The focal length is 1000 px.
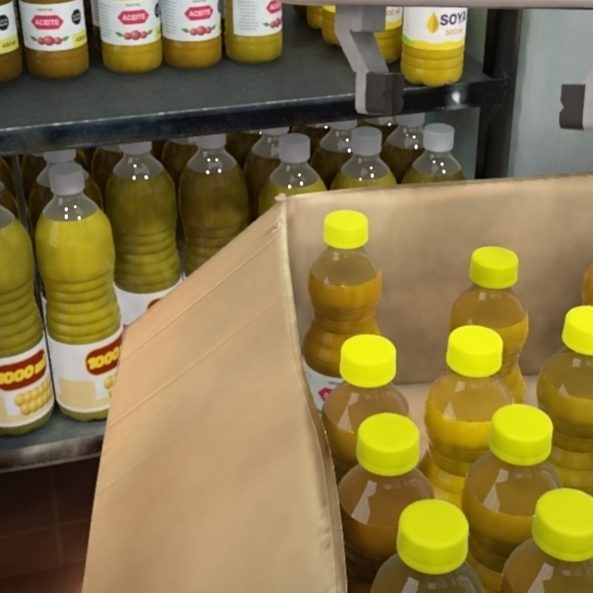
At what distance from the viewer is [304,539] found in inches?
18.99

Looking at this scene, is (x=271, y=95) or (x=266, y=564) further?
(x=271, y=95)

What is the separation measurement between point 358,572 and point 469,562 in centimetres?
6.4

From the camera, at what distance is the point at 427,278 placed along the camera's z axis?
0.822 metres

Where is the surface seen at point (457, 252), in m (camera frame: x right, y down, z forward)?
(0.133, -0.036, 0.812)

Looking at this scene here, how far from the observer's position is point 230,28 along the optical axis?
1.055 meters

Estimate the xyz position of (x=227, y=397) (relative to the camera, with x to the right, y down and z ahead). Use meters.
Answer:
(-0.042, 0.061, 0.613)

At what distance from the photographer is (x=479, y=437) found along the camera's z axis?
1.904 ft

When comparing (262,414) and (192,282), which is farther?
(192,282)

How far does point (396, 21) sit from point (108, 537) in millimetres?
656

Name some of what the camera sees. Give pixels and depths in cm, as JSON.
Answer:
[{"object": "litre oil bottle", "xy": [3, 387], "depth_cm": 105.2}]

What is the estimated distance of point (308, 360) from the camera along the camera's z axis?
0.757 m

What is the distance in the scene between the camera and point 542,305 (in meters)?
0.847

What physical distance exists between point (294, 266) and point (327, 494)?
328 mm

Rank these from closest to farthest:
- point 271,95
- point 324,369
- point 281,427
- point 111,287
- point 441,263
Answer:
point 281,427 → point 324,369 → point 441,263 → point 271,95 → point 111,287

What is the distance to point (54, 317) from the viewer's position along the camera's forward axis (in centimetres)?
104.9

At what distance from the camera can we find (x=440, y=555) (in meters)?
0.440

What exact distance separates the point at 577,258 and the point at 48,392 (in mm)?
586
